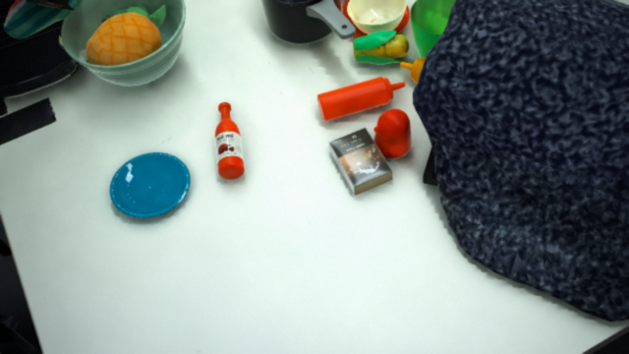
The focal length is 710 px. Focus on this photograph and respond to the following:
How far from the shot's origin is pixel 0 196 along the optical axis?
0.913m

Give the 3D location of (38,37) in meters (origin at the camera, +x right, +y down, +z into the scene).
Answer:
(-0.412, -0.208, 1.067)

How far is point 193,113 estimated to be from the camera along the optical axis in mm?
955

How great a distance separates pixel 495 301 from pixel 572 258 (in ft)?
0.301

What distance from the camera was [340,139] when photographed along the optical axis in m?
0.878

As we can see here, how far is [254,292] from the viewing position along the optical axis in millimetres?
798

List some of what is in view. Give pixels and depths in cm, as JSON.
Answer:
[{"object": "red squeeze bottle", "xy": [362, 98], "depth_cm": 89.8}, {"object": "red toy pepper", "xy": [395, 146], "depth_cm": 85.0}, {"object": "small blue plate", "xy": [143, 188], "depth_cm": 88.8}, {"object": "small printed food box", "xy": [355, 154], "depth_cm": 86.2}, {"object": "toy corn cob", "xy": [373, 46], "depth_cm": 93.4}]

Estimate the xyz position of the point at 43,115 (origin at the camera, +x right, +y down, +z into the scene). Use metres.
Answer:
(-0.372, -0.084, 0.982)

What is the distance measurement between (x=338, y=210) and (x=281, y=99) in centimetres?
19.2

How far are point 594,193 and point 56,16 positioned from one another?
0.649 m

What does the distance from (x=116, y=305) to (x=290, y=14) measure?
0.431 metres

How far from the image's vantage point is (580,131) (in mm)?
718

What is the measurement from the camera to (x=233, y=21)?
3.429ft

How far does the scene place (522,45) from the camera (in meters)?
0.724

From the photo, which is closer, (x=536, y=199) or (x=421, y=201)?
(x=536, y=199)

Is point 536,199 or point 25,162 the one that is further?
point 25,162

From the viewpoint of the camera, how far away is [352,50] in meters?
0.986

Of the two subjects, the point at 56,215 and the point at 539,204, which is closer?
the point at 539,204
